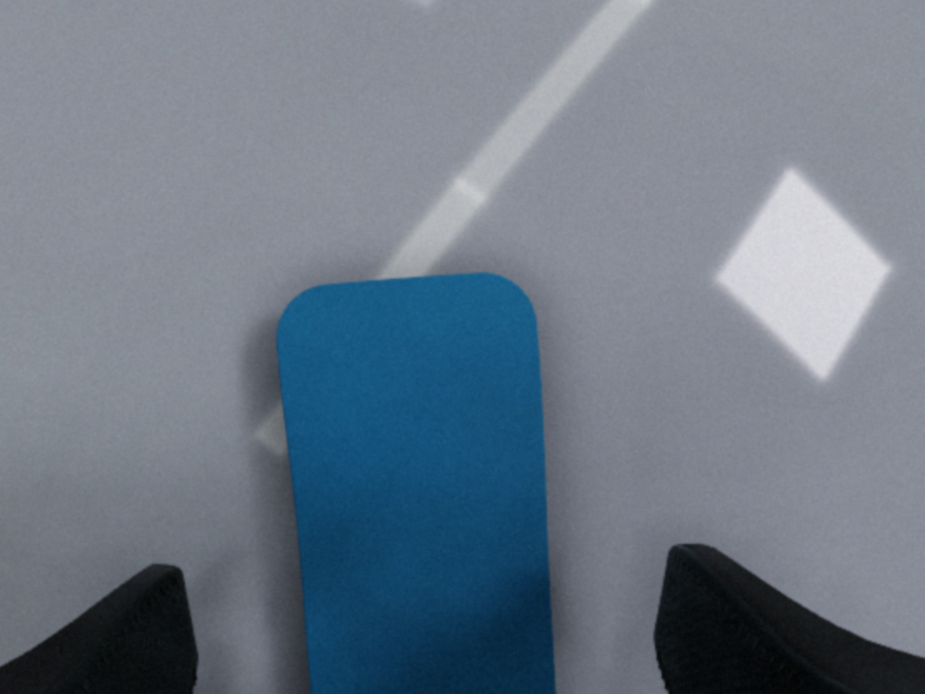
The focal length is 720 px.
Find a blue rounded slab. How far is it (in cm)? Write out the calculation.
Position in the image: (442, 472)
Edges: (300, 554), (548, 535)
Size in the image = √((548 − 300)² + (554 − 535)²) = 249 px
Physical size ≈ 4.7 cm
Distance = focal length × physical size / size in the image = 720 × 4.7 / 249 = 13.6 cm
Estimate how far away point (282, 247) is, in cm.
14.9
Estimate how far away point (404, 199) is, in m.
0.148
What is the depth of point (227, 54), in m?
0.148
